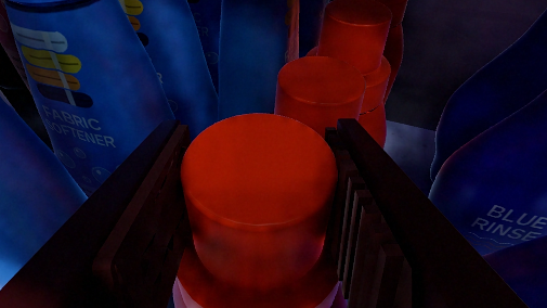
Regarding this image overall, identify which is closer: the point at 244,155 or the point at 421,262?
the point at 421,262

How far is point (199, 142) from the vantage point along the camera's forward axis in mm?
64

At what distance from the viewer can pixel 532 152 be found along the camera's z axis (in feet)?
0.55

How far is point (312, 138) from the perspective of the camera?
0.07 m

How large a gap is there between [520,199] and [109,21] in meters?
0.21

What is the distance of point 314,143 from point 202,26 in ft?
0.63

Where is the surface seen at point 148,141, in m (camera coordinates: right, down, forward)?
(-0.023, -0.002, 0.063)

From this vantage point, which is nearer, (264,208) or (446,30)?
(264,208)

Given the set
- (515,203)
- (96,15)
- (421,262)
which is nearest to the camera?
(421,262)

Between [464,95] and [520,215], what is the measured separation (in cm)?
9.0

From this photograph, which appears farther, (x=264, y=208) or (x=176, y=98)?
(x=176, y=98)

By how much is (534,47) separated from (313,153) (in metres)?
0.21

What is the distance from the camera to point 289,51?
199 millimetres

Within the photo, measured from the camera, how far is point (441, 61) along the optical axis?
30.6 centimetres

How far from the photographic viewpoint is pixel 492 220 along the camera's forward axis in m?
0.20

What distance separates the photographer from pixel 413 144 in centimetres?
33.8

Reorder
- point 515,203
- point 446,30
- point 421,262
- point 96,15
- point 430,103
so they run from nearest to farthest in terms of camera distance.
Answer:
point 421,262 → point 96,15 → point 515,203 → point 446,30 → point 430,103

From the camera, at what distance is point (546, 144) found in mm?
162

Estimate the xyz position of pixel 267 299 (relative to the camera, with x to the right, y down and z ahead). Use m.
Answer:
(-0.001, 0.029, 0.067)

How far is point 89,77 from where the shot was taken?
13.4 cm

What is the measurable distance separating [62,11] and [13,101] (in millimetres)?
321

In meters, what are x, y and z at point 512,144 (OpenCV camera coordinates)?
(0.117, -0.004, 0.171)

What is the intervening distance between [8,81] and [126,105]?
31.3cm
